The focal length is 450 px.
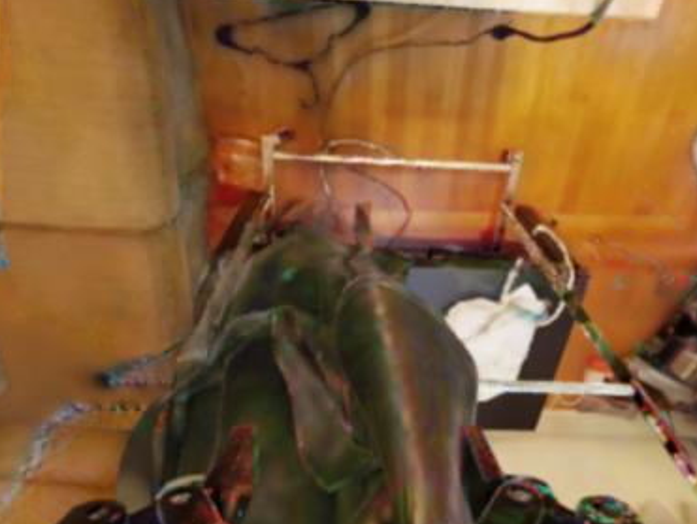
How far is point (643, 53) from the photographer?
1.255m

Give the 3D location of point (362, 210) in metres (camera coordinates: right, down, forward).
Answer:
(0.037, -0.120, 1.075)

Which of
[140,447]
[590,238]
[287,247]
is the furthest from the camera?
[590,238]

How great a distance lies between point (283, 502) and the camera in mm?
413

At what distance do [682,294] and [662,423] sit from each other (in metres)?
1.281

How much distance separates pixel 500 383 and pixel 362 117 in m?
0.922

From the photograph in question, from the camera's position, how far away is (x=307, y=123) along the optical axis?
4.470ft

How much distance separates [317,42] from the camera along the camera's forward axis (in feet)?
4.145

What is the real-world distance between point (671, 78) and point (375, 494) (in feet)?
4.874

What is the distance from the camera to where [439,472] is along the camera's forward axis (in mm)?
340

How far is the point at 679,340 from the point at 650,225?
20.23 inches

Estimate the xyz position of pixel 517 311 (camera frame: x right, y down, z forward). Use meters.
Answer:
(0.417, 0.123, 1.088)

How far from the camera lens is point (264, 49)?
127.5 centimetres

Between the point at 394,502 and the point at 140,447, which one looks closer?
the point at 394,502

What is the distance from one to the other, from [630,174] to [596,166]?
4.68 inches

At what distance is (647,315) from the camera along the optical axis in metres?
1.670

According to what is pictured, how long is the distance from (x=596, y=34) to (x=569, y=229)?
576 millimetres

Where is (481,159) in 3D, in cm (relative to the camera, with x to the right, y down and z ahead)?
(41.4, -31.4, 140.1)

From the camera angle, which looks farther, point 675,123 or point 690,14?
point 675,123

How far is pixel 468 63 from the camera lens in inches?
50.30

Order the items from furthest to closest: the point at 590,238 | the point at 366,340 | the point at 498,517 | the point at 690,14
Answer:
the point at 590,238
the point at 690,14
the point at 366,340
the point at 498,517

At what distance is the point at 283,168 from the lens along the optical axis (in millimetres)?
1427

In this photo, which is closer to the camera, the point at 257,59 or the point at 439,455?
the point at 439,455
